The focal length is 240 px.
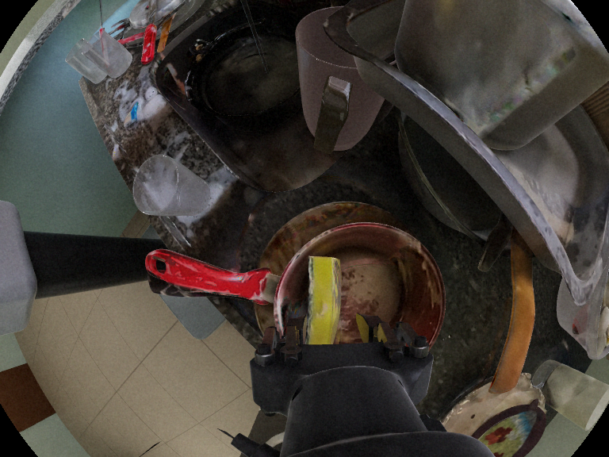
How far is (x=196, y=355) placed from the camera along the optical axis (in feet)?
3.885

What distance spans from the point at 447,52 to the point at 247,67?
0.402 meters

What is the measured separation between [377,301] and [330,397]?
24.1 centimetres

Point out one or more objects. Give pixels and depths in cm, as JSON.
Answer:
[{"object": "translucent drinking cup", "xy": [166, 193], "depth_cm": 28.5}, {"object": "frosted glass", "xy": [96, 51], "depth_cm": 25.6}, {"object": "wooden spatula", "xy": [505, 370], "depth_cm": 11.7}]

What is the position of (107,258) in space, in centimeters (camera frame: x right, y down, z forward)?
(-44.2, 6.7, 41.4)

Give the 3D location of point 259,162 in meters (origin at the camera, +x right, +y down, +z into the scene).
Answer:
(-0.087, -0.129, 0.454)

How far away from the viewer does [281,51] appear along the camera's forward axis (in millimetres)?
393

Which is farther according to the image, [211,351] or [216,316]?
[211,351]

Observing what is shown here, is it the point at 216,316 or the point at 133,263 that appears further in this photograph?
the point at 216,316

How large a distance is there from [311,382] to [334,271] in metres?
0.160

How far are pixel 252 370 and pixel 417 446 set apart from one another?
0.091 metres

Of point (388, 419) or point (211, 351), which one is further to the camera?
point (211, 351)

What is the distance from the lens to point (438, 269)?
211 mm

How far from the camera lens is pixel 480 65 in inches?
4.40

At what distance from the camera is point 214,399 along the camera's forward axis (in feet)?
3.799

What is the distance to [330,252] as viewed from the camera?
0.942 feet

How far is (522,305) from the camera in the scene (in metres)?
0.134

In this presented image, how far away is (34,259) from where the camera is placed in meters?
0.221
